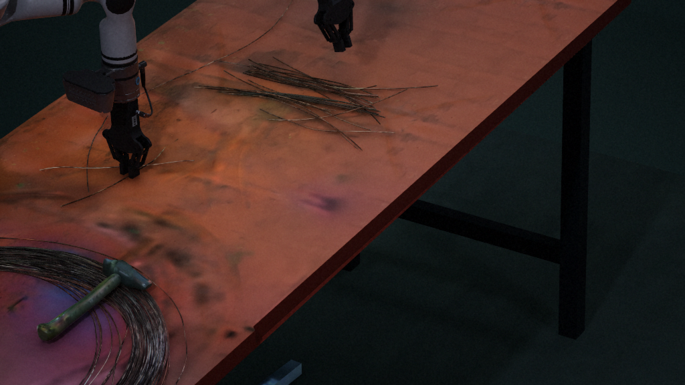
- What's the distance from my viewpoint to the blue-grey bar @ (x=279, y=378)? Use metres. Number only.
= 5.07
- What is the distance between the camera and the hammer @ (x=128, y=276)? Use metres. Number only.
= 3.99
- Which has more distance from the camera: the point at (x=443, y=197) or the point at (x=304, y=213)?
= point at (x=443, y=197)
- What's the depth of the point at (x=562, y=339) in this frame? Use metres. Number only.
= 5.20
- How far does the point at (x=51, y=163) lie from the point of view of this shot? Use metres. Number only.
= 4.35
- I want to know how far the point at (x=90, y=244) is from the camera. Use metres. Number only.
= 4.13
- How far into the scene is the point at (x=65, y=80), counting from the camera? Use metres. Number only.
= 4.14
- In this picture, how far from the camera is the point at (x=328, y=160)? Use metres. Number only.
= 4.34
